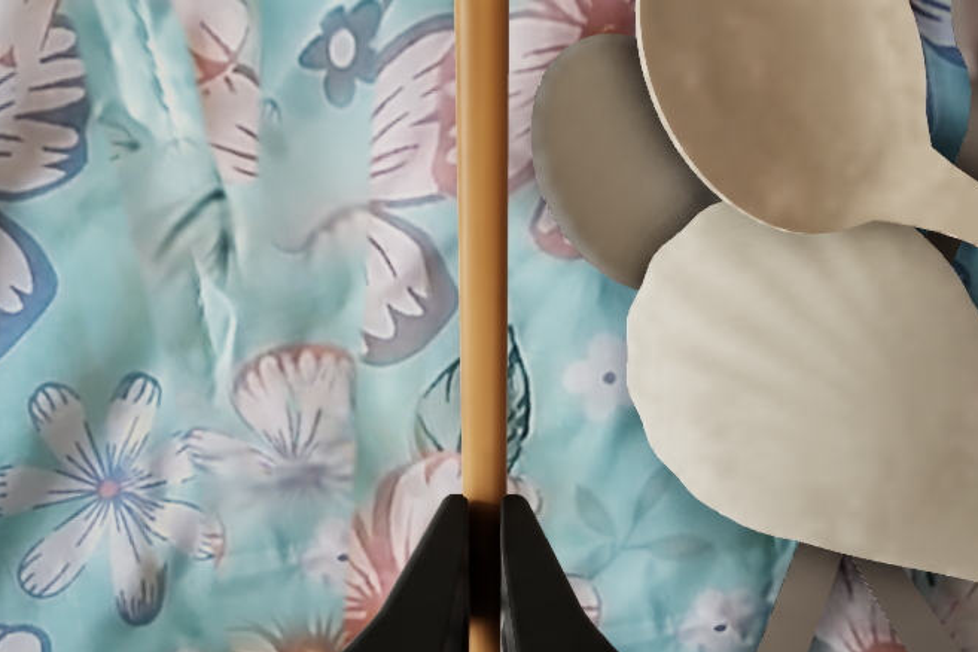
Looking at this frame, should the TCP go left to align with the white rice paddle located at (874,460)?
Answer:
no
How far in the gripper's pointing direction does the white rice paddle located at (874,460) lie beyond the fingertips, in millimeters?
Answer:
46 mm
